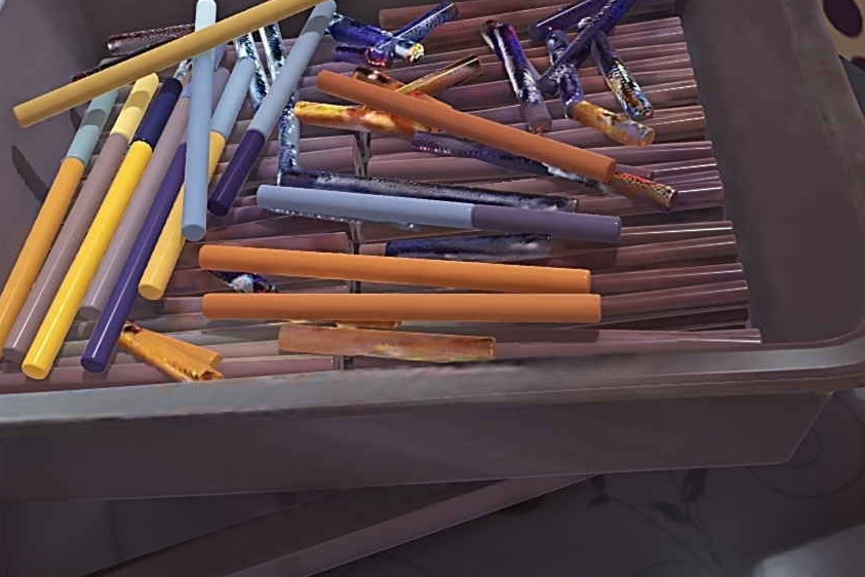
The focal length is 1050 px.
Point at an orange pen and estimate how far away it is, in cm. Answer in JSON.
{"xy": [302, 262], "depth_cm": 32.9}
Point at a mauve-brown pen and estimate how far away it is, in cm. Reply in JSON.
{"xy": [101, 182], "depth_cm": 37.8}
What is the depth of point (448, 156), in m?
0.363
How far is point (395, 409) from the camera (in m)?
0.243
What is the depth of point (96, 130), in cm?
40.2
